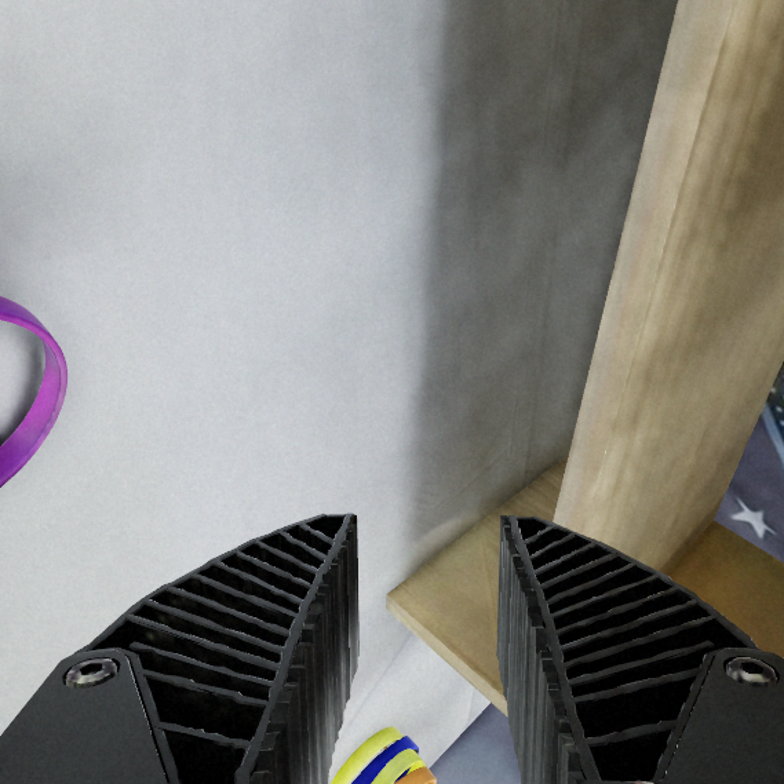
The jaws are nearer to one of the yellow wristband at (x=383, y=736) and the purple wristband at (x=39, y=418), namely the purple wristband.
Pointing the fingers straight at the blue wristband at (x=365, y=779) calls for a shift of 49 mm to the left and 306 mm down.
Measured along the approach axis, the fingertips are short of the blue wristband at (x=365, y=779) by 315 mm.
Aiming the tool tip at pixel (x=623, y=51) without moving forward requires 87 mm to the right and 136 mm up.
The gap between the jaw tips and pixel (x=36, y=186) is about 142 mm.
